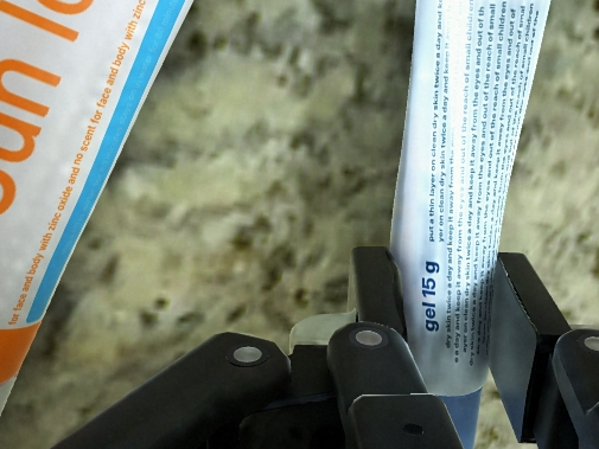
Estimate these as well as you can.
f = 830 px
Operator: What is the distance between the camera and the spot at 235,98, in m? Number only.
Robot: 0.175
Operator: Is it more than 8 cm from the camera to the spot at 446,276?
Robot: Yes
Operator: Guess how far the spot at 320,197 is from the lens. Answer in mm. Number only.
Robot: 188
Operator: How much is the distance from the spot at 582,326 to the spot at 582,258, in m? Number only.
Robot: 0.074
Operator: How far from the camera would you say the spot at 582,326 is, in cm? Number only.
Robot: 14.3
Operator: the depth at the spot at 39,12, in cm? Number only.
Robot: 13.7
